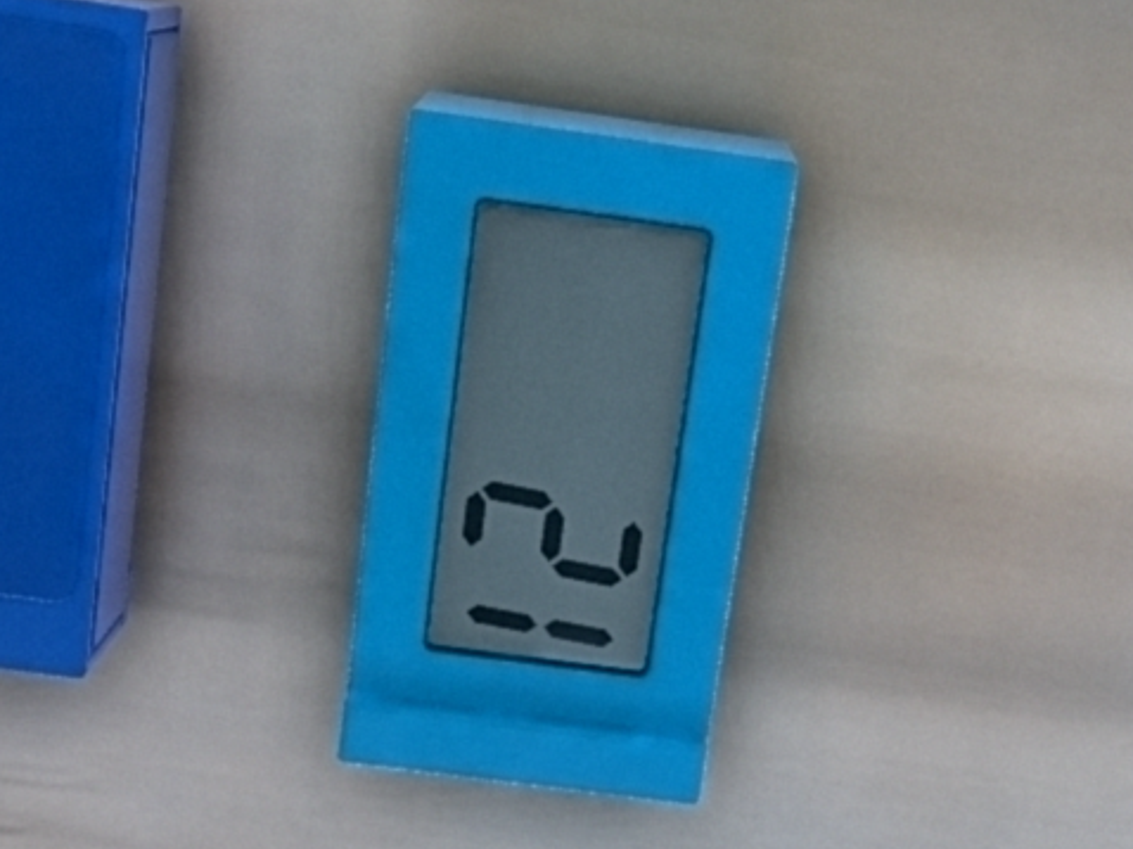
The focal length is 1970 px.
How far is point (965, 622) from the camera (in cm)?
19.7
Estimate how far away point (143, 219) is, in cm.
17.5
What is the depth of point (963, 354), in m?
0.190
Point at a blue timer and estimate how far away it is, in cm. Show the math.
Pixel: (600, 368)
Edges: (522, 784), (606, 116)
Size in pixels = sqrt((606 - 522)^2 + (784 - 116)^2) = 673 px
True size ≈ 6.2 cm
Distance = focal length * true size / size in pixels = 1970 * 6.2 / 673 = 18.1 cm
